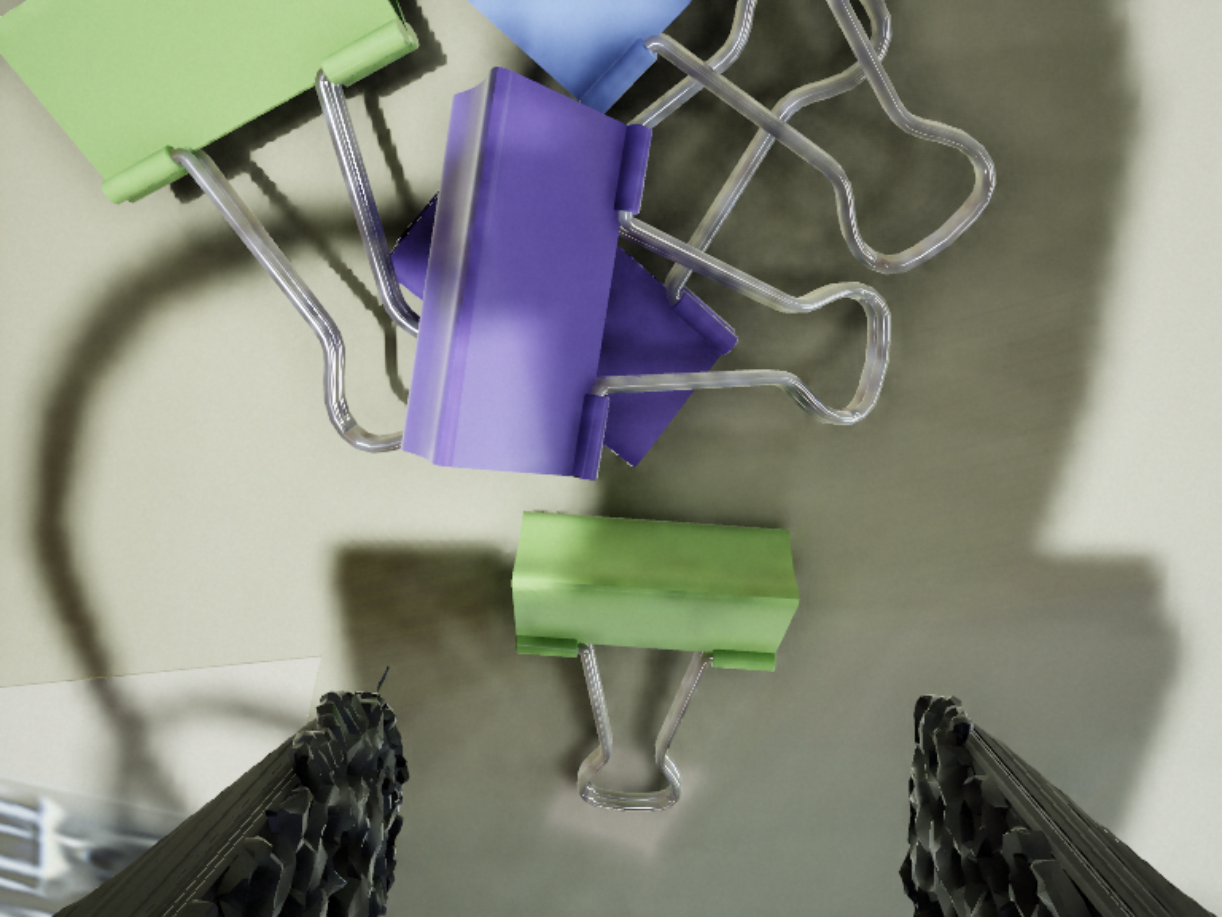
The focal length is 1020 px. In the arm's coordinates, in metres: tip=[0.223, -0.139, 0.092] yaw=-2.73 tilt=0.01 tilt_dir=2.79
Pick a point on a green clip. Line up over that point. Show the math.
Green clip: pixel (619, 564)
Spot straight below the gripper: (647, 613)
Error right in the image ≈ -0.003 m
Error up in the image ≈ 0.006 m
Image right, in the arm's axes = (cos(yaw), sin(yaw)) = (cos(-2.73), sin(-2.73)) = (-0.916, -0.400)
Image up, in the arm's axes = (-sin(yaw), cos(yaw)) = (0.400, -0.916)
Move = error right · image right + error up · image up = -0.003 · (-0.916, -0.400) + 0.006 · (0.400, -0.916) = (0.005, -0.004) m
Goal = tip + move = (0.223, -0.139) + (0.005, -0.004) = (0.228, -0.143) m
Length of the move = √(0.005² + (-0.004)²) = 0.006 m
Lined up to begin with (within 0.02 m)? 0.006 < 0.02, so yes
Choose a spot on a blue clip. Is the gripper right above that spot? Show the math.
Blue clip: pixel (607, 35)
Spot straight below the gripper: (647, 613)
Error right in the image ≈ -0.004 m
Error up in the image ≈ 0.062 m
Image right, in the arm's axes = (cos(yaw), sin(yaw)) = (cos(-2.73), sin(-2.73)) = (-0.916, -0.400)
Image up, in the arm's axes = (-sin(yaw), cos(yaw)) = (0.400, -0.916)
Move = error right · image right + error up · image up = -0.004 · (-0.916, -0.400) + 0.062 · (0.400, -0.916) = (0.028, -0.055) m
Goal = tip + move = (0.223, -0.139) + (0.028, -0.055) = (0.251, -0.194) m
Length of the move = √(0.028² + (-0.055)²) = 0.062 m
Lined up (within 0.02 m)? 0.062 ≥ 0.02, so no
